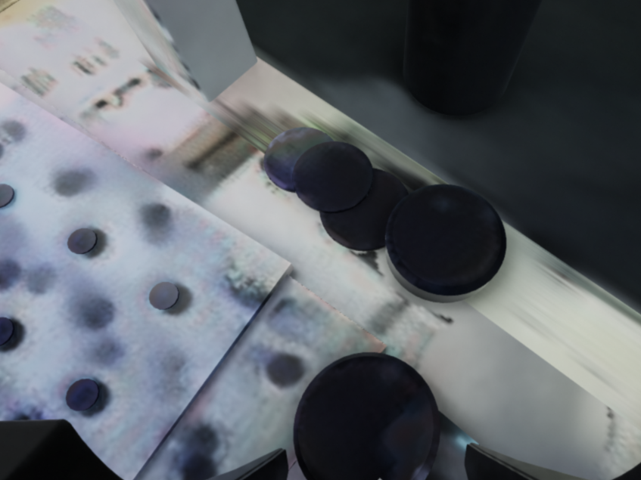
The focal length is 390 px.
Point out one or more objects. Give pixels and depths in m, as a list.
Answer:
- black disc (368,401): 0.152 m

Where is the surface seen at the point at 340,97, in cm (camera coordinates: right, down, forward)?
(1.6, -9.6, 27.3)

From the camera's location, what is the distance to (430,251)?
0.577 ft

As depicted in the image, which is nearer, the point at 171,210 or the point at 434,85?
the point at 171,210

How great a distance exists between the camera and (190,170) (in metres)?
0.234

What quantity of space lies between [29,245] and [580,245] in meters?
0.290

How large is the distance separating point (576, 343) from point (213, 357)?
0.555ft

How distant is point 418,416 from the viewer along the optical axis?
0.471 feet

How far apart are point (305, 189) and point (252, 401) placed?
4.26 inches

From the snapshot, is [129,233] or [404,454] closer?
[404,454]

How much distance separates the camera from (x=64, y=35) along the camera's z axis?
11.33 inches

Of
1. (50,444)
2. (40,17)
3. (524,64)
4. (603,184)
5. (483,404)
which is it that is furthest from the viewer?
(40,17)

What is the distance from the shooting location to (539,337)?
0.170 m

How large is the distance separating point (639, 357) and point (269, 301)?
17.8 centimetres

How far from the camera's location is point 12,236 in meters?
0.216

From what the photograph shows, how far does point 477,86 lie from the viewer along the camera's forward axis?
8.88 inches

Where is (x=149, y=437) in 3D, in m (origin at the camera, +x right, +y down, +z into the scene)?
(-0.070, 0.084, 0.175)

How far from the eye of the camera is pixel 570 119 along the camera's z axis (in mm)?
241
